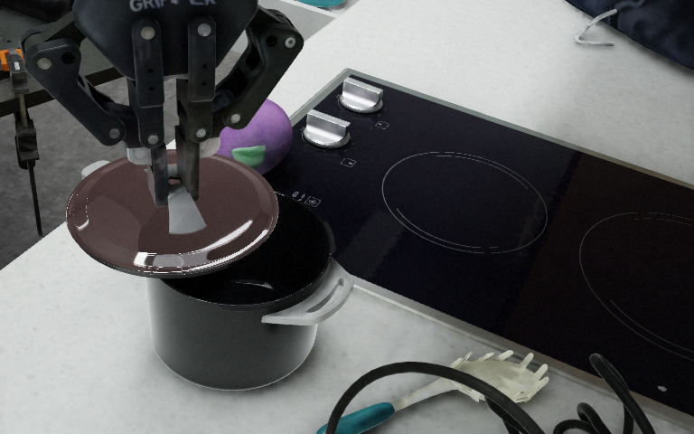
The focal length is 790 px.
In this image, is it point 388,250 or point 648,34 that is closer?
point 388,250

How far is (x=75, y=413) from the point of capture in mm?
463

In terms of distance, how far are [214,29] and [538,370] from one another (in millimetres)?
304

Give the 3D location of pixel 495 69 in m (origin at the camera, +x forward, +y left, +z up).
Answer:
(0.887, -0.166, 0.165)

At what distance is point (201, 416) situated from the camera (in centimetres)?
47.3

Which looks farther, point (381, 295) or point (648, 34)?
point (648, 34)

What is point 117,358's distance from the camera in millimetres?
499

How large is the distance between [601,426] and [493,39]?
0.614 metres

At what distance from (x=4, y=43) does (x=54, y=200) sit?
3.318ft

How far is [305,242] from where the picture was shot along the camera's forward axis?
52.7 centimetres

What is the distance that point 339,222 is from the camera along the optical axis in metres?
0.627

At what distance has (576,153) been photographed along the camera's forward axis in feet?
2.481

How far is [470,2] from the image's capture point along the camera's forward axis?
3.386 feet

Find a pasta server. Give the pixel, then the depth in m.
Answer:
(518,387), 0.515 m

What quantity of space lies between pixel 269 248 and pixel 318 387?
105 millimetres

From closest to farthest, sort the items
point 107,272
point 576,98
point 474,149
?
point 107,272 → point 474,149 → point 576,98

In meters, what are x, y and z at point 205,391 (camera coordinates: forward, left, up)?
(0.487, 0.087, -0.107)

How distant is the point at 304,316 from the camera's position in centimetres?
44.6

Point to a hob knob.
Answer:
[362,95]
